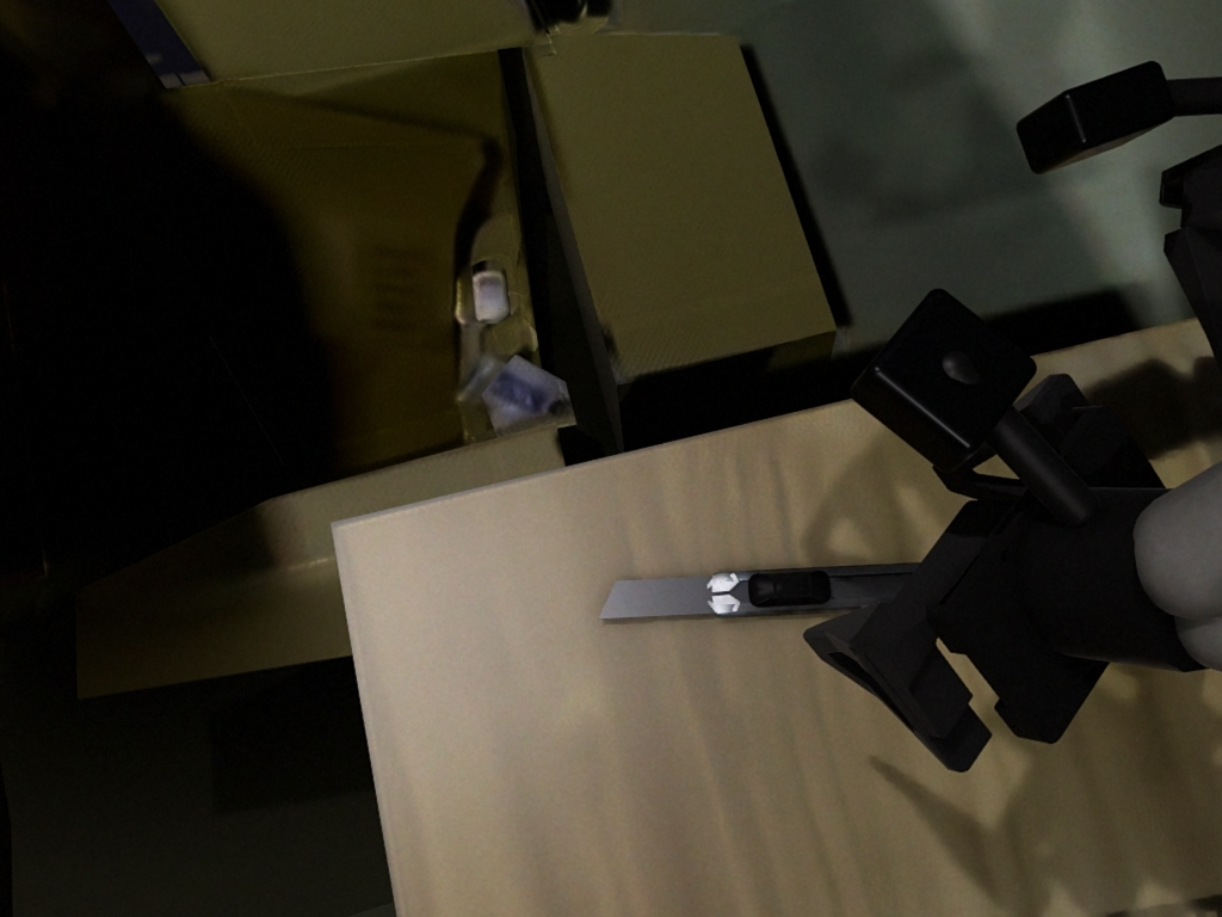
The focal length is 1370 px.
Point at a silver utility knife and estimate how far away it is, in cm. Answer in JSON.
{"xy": [801, 599], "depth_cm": 63.5}
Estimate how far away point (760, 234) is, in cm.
125.6
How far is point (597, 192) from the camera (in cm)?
128.5
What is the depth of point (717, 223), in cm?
126.4
